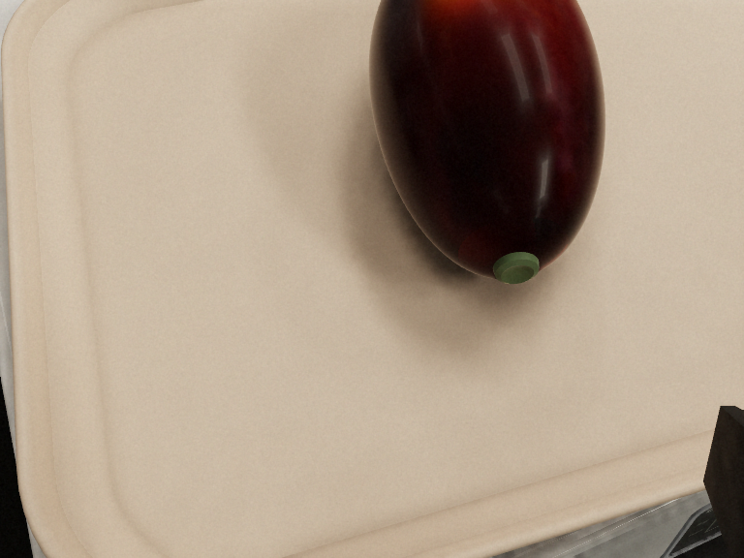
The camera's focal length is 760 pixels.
Along the tool axis, the dark red mango sits beyond the tool tip by four inches.
Distance from the fingertips to point 244,34: nine inches.
The dark red mango is positioned to the gripper's right.
The approach-axis offset between the TCP and point 223,2 is ten inches.
